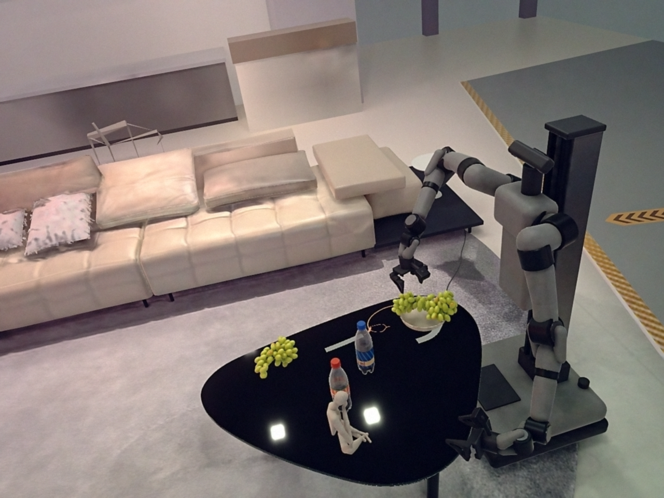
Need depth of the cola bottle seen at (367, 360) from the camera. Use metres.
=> 1.82
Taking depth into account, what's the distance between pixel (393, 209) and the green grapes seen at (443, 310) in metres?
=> 1.35
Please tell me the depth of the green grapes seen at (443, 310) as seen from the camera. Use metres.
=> 2.00
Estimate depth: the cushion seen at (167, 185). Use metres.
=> 3.17
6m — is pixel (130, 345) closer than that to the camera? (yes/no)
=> Yes.
